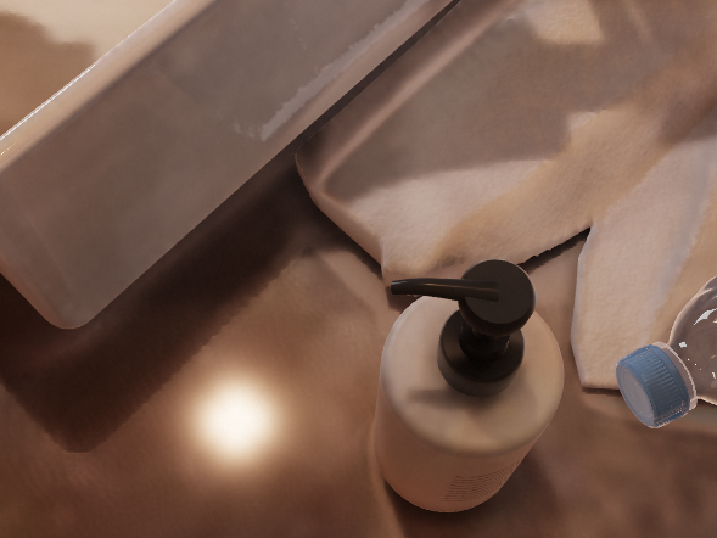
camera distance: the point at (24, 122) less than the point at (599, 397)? Yes.
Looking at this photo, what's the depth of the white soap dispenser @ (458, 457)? Around 14.0 in.
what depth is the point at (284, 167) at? Around 20.4 in.
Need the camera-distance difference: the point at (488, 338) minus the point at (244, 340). Around -5.9 in.
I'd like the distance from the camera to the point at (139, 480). Around 17.9 in.
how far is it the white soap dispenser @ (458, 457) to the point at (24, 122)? Around 7.0 in.
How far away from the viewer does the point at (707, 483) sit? Around 18.2 in.
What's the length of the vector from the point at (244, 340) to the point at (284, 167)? Around 3.6 in.
